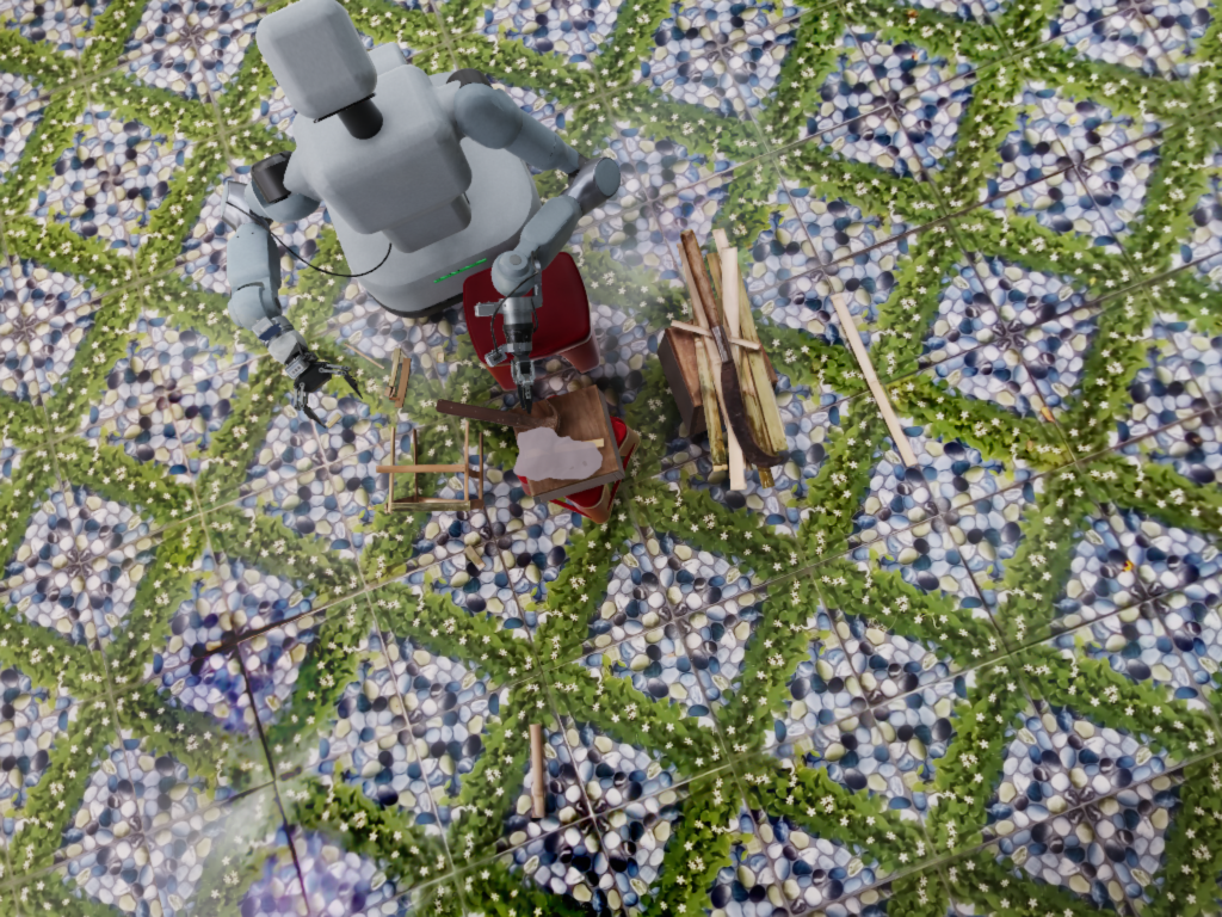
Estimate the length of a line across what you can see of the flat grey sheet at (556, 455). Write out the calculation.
Actual size ~ 19.3 cm
Edges: (519, 451), (601, 461)
Size in the image = sqrt((601 - 519)**2 + (461 - 451)**2) = 83 px
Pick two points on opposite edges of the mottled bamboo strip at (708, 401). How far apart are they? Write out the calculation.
Actual size ~ 36.4 cm
Edges: (698, 333), (720, 470)
Size in the image = sqrt((720 - 698)**2 + (470 - 333)**2) = 139 px
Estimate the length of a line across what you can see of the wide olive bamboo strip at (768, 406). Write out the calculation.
Actual size ~ 27.3 cm
Edges: (753, 348), (781, 451)
Size in the image = sqrt((781 - 753)**2 + (451 - 348)**2) = 107 px
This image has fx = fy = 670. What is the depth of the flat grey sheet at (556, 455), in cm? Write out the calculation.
Distance = focal length * actual size / size in the image = 670 * 19.3 / 83 = 155.8 cm
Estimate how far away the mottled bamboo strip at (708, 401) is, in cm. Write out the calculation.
Distance = focal length * actual size / size in the image = 670 * 36.4 / 139 = 175.5 cm
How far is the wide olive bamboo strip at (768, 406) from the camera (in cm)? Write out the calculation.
Distance = focal length * actual size / size in the image = 670 * 27.3 / 107 = 170.9 cm
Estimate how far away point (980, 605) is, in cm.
184.8
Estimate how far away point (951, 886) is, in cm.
174.2
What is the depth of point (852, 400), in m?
1.966
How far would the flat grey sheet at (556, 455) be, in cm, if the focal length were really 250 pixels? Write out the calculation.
Distance = focal length * actual size / size in the image = 250 * 19.3 / 83 = 58.1 cm
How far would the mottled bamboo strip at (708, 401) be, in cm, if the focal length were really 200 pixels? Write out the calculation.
Distance = focal length * actual size / size in the image = 200 * 36.4 / 139 = 52.4 cm
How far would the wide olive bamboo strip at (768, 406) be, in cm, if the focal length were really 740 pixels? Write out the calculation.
Distance = focal length * actual size / size in the image = 740 * 27.3 / 107 = 188.8 cm
